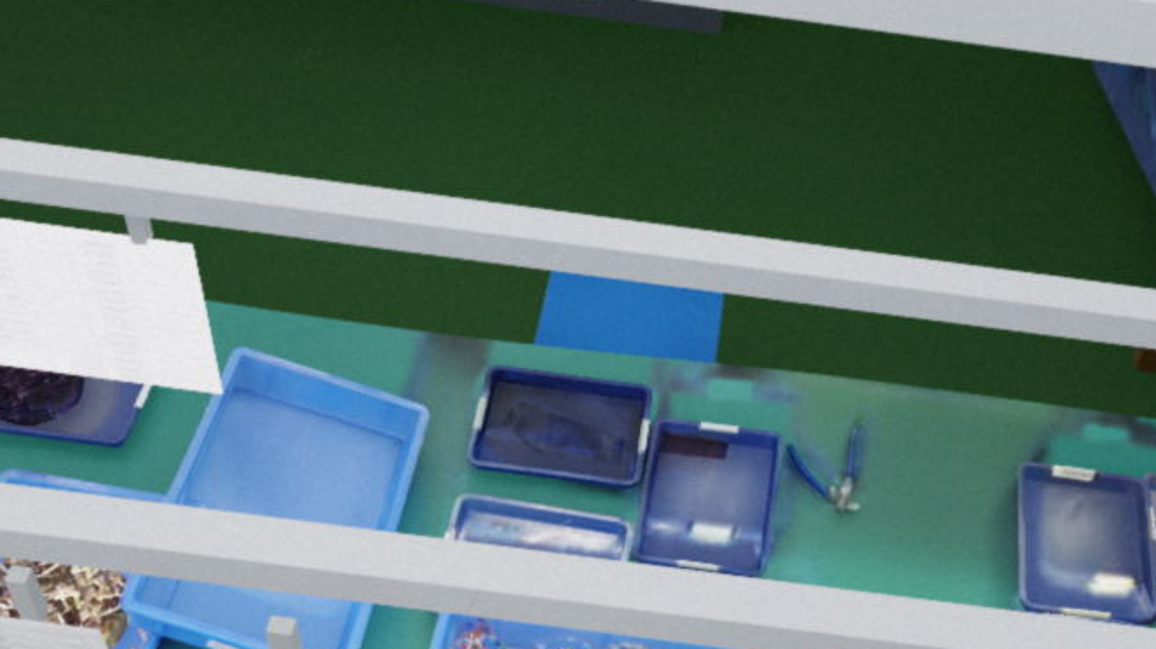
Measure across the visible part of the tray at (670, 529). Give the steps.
Physical size ≈ 16.3 cm
Edges: (643, 489), (775, 506)
Size in pixels = √((775 − 643)² + (506 − 489)²) = 133 px
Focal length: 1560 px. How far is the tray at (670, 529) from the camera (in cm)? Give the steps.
Distance = focal length × physical size / size in pixels = 1560 × 16.3 / 133 = 191.2 cm
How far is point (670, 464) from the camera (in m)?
1.97
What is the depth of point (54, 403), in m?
1.90
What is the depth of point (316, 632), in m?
1.75
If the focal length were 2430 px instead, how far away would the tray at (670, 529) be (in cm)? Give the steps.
Distance = focal length × physical size / size in pixels = 2430 × 16.3 / 133 = 297.8 cm
